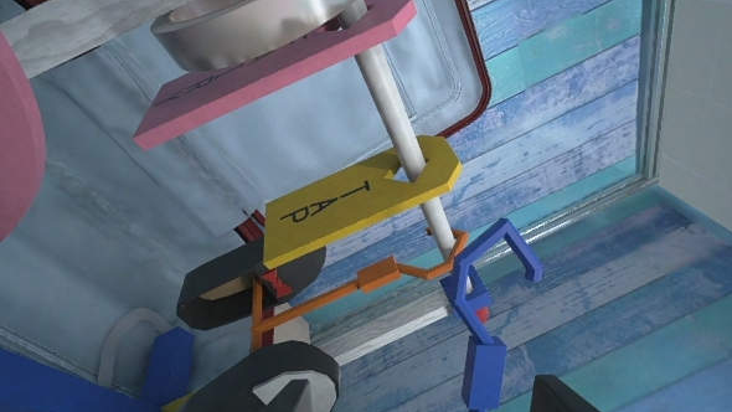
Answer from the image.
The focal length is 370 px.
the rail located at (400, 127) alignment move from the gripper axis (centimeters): 0.4 left and 3.9 up
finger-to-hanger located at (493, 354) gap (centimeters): 10.8
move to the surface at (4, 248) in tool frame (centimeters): 34.1 left, 7.6 down and 21.9 forward
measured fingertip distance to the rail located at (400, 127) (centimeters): 14.5
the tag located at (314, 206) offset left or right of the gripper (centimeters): 5.8 left
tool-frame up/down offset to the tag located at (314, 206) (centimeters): 1.4 down
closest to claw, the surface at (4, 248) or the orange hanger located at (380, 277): orange hanger located at (380, 277)
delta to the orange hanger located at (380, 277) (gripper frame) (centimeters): 1.8 left, 8.2 down and 18.3 forward
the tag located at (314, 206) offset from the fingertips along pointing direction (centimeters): 15.6
